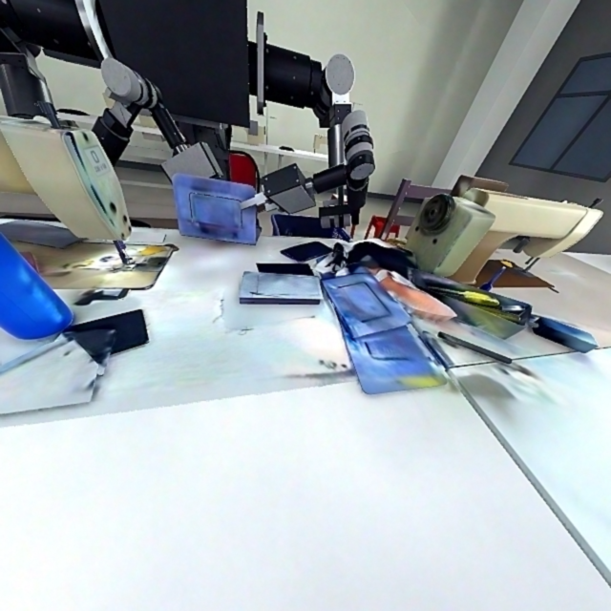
the beige sewing machine near x=82, y=196 depth (from camera)	306 mm
depth of the surface at x=114, y=66	405 mm
the blue templates near x=350, y=295 distance to camera	449 mm
the surface at x=388, y=550 distance from lens	184 mm
the surface at x=189, y=329 distance from viewpoint	331 mm
farther target (the surface at x=185, y=305, the surface at x=308, y=470)	the surface at x=185, y=305
